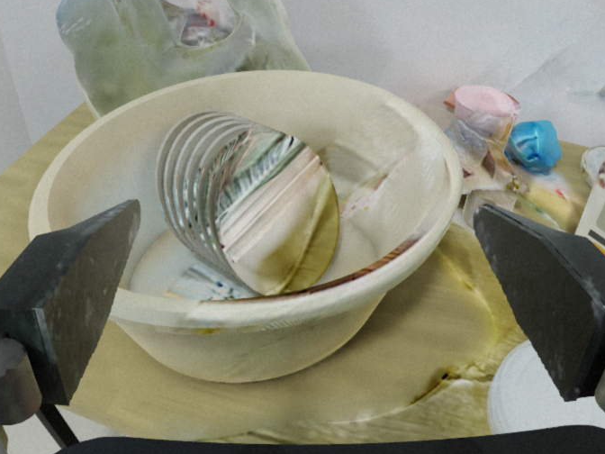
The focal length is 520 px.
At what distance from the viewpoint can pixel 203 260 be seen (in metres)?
0.513

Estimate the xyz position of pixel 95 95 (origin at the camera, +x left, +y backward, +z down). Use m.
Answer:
(0.258, -0.602, -0.168)

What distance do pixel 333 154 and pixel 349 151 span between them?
2.0 cm

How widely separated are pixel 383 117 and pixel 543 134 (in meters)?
0.292

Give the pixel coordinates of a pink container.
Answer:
[486,115]

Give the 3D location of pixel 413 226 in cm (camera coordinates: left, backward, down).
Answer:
(-9.6, -44.2, 0.0)

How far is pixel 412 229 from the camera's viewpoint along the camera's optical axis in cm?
44.2

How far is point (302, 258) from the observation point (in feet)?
1.660

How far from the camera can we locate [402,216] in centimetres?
48.4

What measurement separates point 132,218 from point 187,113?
1.395ft

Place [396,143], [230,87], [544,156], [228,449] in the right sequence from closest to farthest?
[228,449] → [396,143] → [230,87] → [544,156]

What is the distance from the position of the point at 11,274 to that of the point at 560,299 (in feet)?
0.323

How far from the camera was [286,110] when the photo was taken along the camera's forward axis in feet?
1.802

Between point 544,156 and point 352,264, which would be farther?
point 544,156

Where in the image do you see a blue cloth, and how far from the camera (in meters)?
[538, 152], 0.641 meters

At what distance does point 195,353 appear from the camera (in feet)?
1.152

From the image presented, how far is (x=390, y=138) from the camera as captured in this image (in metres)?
0.502

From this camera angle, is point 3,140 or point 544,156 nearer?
point 544,156

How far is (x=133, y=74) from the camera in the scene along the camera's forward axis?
0.591 m
